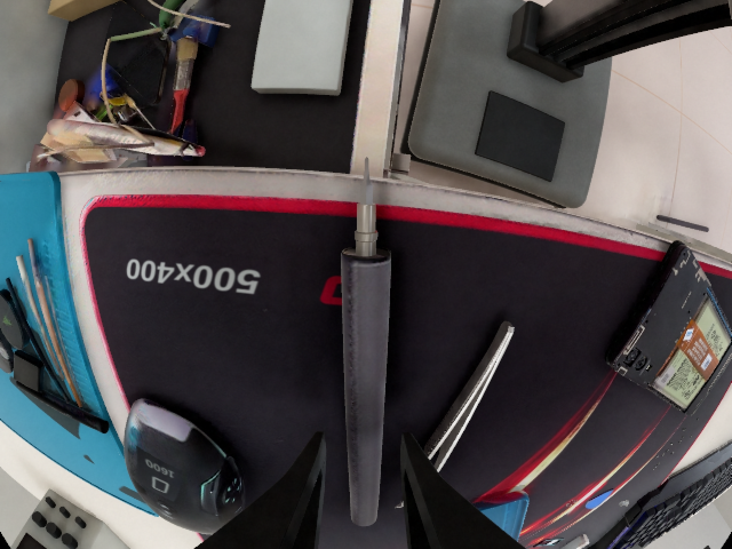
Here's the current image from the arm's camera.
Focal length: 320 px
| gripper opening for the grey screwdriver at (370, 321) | 1.5 cm |
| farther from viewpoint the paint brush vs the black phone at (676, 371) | the paint brush |
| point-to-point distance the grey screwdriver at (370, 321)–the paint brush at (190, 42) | 27.1 cm |
